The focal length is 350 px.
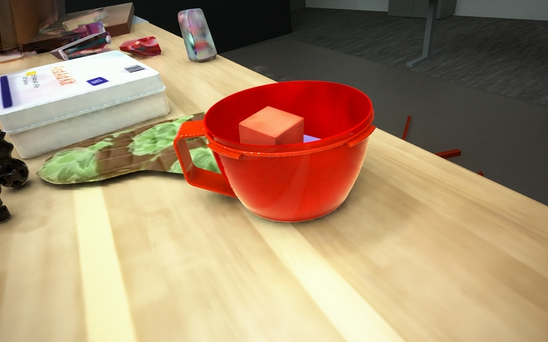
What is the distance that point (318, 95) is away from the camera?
0.34 metres

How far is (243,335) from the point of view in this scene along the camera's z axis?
0.21m

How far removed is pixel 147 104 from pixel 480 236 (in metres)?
0.44

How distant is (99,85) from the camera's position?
471mm

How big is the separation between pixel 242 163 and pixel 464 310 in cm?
16.6

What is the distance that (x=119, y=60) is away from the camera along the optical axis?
59.2 centimetres

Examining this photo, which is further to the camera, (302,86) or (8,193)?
(8,193)

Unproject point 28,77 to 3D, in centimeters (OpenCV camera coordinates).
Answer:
(-38.6, -14.8, 55.2)

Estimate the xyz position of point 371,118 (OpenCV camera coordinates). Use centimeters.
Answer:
(7.3, -3.9, 26.3)

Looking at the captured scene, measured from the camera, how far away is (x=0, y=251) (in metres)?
0.30

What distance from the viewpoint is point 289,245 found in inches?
10.52

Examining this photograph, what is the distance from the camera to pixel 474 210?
280 mm

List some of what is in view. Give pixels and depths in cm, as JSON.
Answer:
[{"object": "red bowl", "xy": [271, 177], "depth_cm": 24.6}, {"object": "white box", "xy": [69, 90], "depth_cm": 46.4}]

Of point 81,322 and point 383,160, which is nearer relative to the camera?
point 81,322

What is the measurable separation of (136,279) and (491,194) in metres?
0.29

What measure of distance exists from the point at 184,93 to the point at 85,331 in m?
0.45

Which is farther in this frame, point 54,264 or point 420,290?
point 54,264

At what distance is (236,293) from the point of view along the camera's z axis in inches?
9.22
